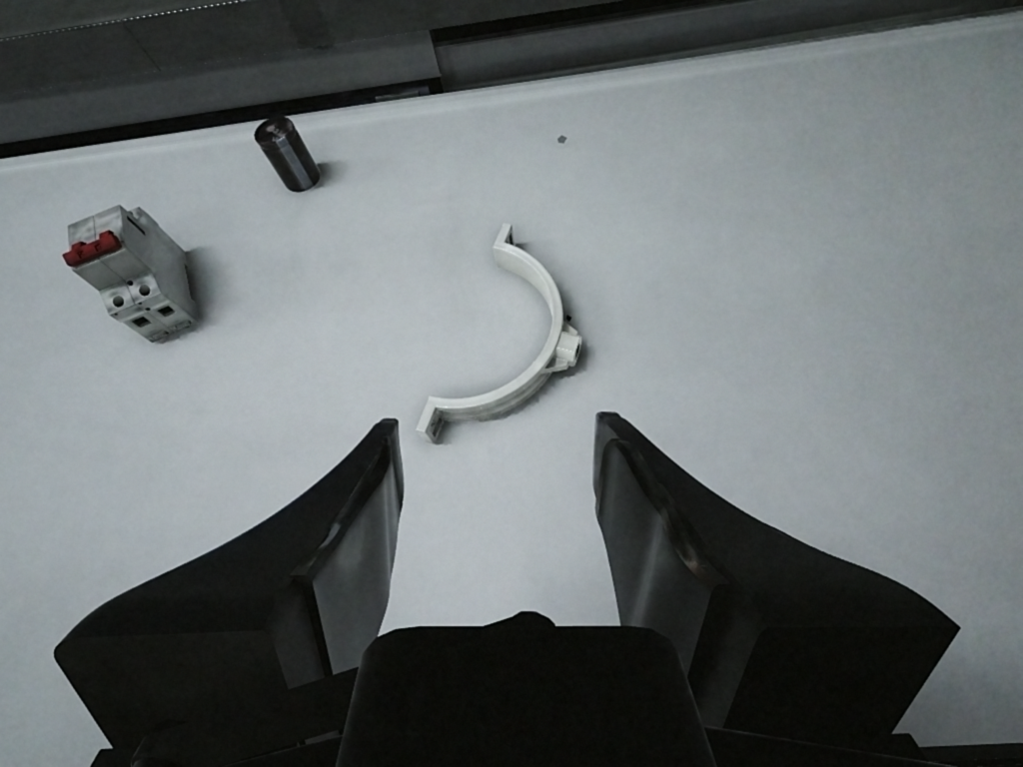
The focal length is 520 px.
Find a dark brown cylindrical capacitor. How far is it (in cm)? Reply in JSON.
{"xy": [283, 148], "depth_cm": 37.4}
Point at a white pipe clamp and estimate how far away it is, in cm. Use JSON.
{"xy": [495, 403], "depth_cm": 29.7}
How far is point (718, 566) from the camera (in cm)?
6.5
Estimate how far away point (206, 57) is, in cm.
39.8
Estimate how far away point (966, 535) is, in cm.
25.0
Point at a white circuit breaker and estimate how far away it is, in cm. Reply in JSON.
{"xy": [114, 259], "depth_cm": 31.5}
